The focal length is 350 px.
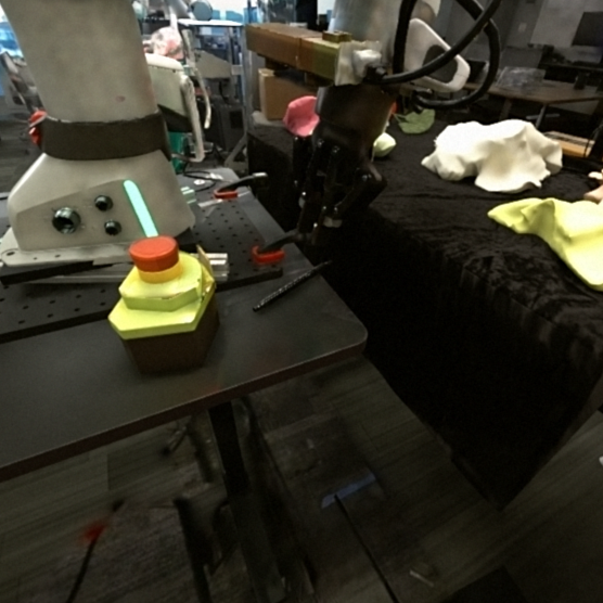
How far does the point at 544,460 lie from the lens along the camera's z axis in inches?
15.33

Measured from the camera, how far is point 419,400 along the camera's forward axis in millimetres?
574

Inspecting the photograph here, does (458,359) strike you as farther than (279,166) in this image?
No

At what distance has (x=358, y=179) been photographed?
332 mm

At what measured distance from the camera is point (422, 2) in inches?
10.56

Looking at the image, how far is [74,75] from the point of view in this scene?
0.33 metres

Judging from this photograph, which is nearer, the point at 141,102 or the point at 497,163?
the point at 141,102

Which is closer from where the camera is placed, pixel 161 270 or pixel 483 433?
pixel 161 270

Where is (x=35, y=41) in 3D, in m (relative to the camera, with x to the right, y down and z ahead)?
(-0.232, -0.227, 0.312)

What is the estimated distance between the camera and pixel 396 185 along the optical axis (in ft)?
2.05

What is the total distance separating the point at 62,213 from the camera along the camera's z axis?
1.240 feet

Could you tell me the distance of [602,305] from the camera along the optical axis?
1.154ft

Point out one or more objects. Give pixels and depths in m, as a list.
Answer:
- emergency stop button (146, 324): 0.302 m
- white towel (505, 167): 0.615 m

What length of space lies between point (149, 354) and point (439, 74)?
35.5cm

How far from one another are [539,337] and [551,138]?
1.25m

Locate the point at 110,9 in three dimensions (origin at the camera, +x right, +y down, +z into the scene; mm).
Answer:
(-169, -259, 313)

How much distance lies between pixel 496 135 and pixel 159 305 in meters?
0.62

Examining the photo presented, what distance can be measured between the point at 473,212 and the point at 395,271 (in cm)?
16.0
